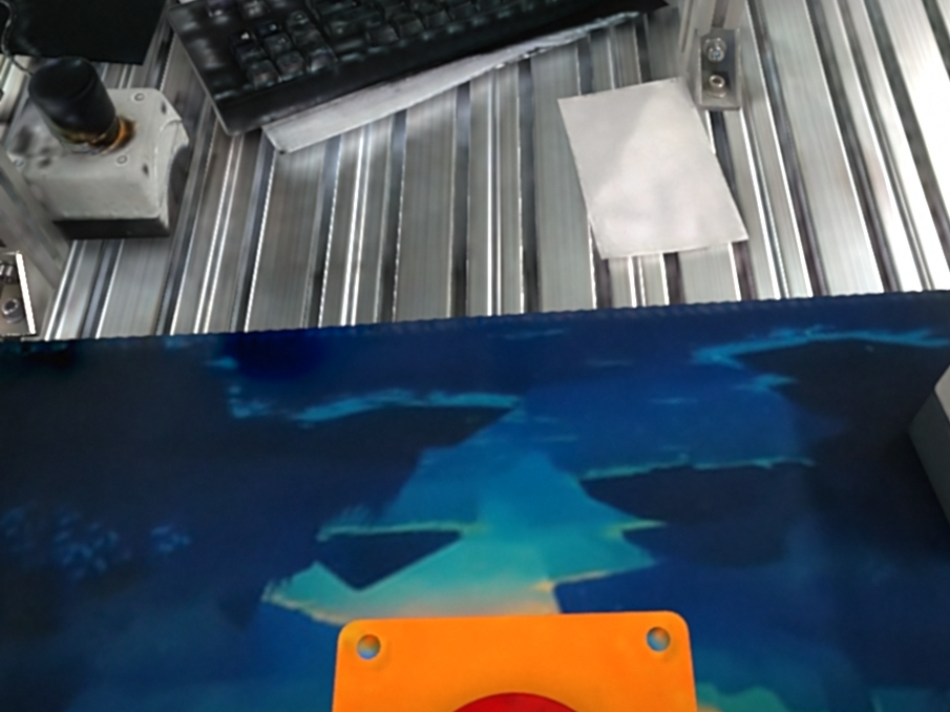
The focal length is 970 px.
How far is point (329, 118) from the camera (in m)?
0.60
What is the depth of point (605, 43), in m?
0.65
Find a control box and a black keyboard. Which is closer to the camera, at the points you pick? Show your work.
Control box: pixel (77, 153), depth ≈ 52.2 cm
Black keyboard: pixel (340, 25), depth ≈ 61.1 cm
Comparison: 52.2 < 61.1
Answer: control box
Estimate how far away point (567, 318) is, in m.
0.52
